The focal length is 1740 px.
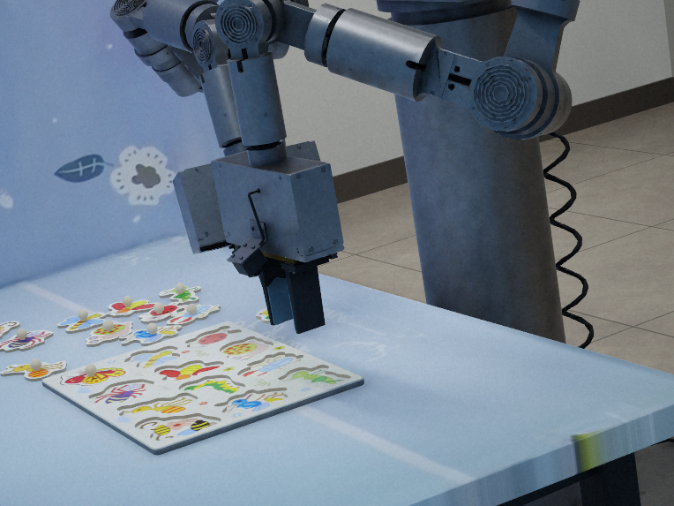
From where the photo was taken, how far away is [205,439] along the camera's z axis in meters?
1.595

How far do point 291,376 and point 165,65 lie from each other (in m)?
0.550

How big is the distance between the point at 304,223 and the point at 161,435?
0.240 meters

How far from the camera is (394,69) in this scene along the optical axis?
1.558 meters

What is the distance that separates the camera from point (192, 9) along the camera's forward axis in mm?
1949

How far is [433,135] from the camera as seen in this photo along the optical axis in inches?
76.45

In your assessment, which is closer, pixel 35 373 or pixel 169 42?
pixel 35 373

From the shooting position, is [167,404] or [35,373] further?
[35,373]

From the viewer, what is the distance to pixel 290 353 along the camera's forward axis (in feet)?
5.833

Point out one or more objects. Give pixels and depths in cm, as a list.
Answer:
- white puzzle board (233, 373): 174.3 cm

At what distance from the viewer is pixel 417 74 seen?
1558mm

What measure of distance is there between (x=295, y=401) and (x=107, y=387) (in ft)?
0.775

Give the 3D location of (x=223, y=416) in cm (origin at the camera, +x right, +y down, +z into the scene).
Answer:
(-10.6, 15.2, 162.7)

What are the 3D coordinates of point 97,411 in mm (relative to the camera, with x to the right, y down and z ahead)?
(-233, 155, 1697)

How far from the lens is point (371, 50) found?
156.4cm

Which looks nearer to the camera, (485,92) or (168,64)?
(485,92)

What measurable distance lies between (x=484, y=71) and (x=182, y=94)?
68.0 centimetres

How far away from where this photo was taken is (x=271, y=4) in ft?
5.255
